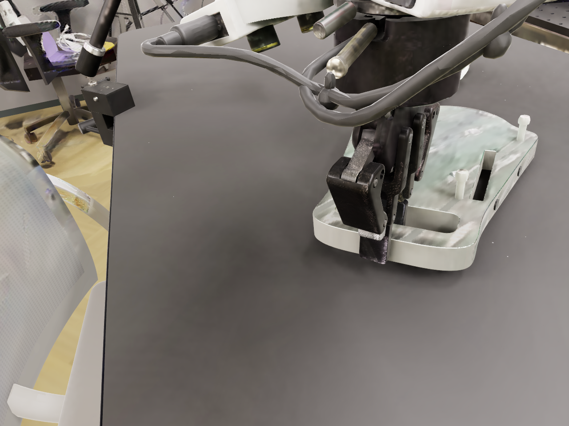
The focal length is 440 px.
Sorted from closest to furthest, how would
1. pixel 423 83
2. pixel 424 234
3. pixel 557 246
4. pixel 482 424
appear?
1. pixel 423 83
2. pixel 482 424
3. pixel 424 234
4. pixel 557 246

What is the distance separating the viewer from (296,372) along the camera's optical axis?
289 mm

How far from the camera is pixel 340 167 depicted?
25.4cm

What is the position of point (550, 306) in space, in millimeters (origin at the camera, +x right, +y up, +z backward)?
(185, -65, -308)

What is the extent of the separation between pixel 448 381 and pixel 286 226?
0.196 metres

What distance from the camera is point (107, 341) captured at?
32.8cm

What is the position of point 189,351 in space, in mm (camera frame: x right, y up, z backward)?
(-67, -98, -312)

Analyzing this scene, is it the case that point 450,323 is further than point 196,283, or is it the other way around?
point 196,283

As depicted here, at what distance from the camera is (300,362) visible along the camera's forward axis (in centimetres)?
29.4

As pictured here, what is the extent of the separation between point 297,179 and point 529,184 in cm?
22.7

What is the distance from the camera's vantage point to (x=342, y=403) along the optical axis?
0.268 metres

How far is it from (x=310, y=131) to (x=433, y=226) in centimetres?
25.3

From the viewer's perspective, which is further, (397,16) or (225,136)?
(225,136)

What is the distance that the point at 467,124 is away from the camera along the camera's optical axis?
1.584ft

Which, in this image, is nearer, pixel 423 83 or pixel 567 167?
pixel 423 83

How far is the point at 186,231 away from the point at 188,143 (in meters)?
0.190

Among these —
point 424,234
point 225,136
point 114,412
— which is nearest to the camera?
point 114,412

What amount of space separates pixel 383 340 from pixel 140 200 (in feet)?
0.992

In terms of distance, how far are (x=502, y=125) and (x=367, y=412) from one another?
34.9 cm

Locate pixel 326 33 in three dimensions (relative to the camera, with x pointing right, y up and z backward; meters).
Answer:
(0.020, 0.086, -0.211)

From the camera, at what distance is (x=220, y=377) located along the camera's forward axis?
29.2cm

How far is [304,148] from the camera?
531 millimetres

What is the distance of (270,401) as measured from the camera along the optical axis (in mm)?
274
